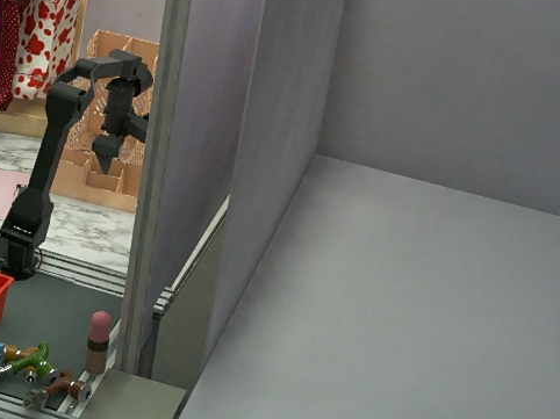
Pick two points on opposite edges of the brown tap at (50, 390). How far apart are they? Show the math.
True size ~ 12.5 cm
Endpoints: (24, 395), (88, 383)
Apparent size = sqrt((88 - 24)**2 + (395 - 383)**2) = 65 px
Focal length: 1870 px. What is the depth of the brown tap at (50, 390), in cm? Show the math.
Depth = focal length * true size / apparent size = 1870 * 12.5 / 65 = 359.6 cm
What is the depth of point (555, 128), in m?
4.423
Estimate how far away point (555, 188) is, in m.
4.489
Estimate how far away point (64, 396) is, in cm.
358.1
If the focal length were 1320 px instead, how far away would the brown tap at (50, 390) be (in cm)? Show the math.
Depth = focal length * true size / apparent size = 1320 * 12.5 / 65 = 253.8 cm
